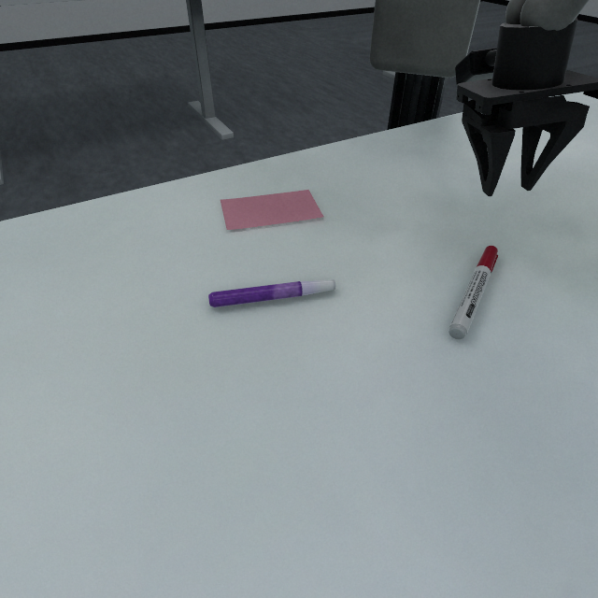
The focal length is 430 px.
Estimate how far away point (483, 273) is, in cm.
44.5
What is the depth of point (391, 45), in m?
0.762
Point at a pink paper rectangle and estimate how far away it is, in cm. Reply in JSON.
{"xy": [284, 210], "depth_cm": 56.0}
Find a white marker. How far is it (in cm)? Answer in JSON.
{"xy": [473, 293], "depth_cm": 42.1}
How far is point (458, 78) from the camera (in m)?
0.462
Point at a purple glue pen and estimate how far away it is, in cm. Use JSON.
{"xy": [225, 295], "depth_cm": 42.0}
